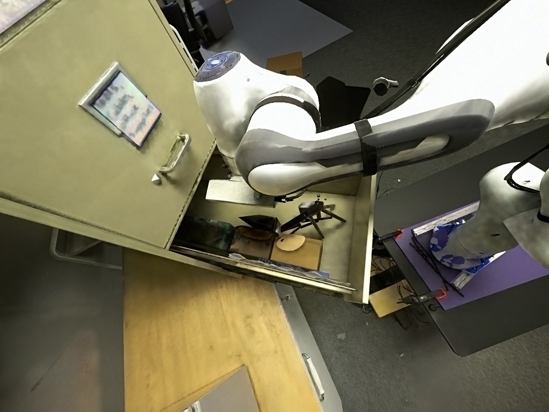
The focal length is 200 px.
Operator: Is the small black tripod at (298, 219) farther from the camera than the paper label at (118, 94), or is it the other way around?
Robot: The small black tripod.
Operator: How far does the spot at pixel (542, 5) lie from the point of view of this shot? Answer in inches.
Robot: Approximately 6.1 inches.
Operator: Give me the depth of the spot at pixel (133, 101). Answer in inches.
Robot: Approximately 12.2 inches.
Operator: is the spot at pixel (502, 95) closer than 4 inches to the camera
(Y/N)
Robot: N.
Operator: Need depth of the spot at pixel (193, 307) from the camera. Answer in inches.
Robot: Approximately 31.1 inches.
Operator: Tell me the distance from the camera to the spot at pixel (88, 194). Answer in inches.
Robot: Approximately 10.9 inches.
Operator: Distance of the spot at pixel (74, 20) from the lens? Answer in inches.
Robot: Approximately 9.4 inches.
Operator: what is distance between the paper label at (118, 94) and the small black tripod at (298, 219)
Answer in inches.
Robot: Approximately 15.4 inches.
